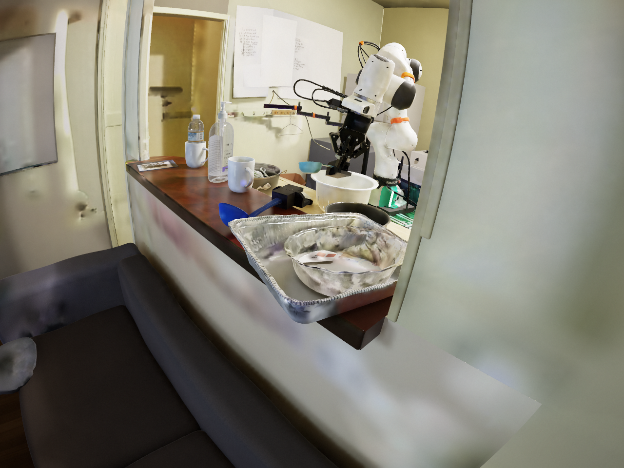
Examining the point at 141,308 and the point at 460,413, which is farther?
the point at 141,308

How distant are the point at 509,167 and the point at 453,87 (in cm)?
11.5

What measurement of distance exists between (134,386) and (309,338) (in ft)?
2.480

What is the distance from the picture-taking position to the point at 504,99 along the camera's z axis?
0.942ft

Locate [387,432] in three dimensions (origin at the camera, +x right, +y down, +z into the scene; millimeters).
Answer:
(155, 408, 552)

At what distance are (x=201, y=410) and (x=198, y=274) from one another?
0.441 m

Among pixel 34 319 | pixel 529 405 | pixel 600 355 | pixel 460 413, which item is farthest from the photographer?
pixel 34 319

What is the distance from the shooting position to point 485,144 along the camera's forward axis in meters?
0.319

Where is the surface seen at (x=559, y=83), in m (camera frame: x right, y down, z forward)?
(0.262, -0.159, 0.237)

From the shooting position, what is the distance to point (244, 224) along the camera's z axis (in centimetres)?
57.9

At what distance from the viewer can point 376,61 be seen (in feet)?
2.495

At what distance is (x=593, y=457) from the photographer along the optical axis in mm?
252

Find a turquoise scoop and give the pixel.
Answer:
(316, 168)

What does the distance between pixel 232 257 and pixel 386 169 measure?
38.31 inches

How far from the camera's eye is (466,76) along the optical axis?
31.0 cm

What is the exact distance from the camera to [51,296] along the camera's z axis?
1036 mm

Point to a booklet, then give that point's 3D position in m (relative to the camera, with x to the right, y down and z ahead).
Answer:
[149, 167], at (-0.634, -0.259, 1.113)

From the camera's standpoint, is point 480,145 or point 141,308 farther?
point 141,308

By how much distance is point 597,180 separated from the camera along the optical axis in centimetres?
23.5

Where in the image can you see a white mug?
(239, 181)

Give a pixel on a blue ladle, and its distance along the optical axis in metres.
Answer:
(230,213), 0.660 metres

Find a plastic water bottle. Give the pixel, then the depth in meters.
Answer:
(198, 135), 1.108 meters

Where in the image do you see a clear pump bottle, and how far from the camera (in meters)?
(225, 136), 0.956 meters
